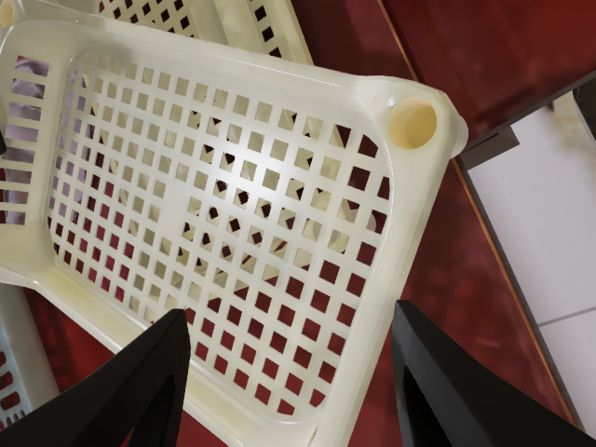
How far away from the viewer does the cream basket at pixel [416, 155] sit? 159 mm
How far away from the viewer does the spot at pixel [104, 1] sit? 393 mm
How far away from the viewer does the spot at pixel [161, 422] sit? 100 mm
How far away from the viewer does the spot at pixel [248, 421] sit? 246 mm
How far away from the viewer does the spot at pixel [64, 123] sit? 439 mm
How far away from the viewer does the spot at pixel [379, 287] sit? 168 mm
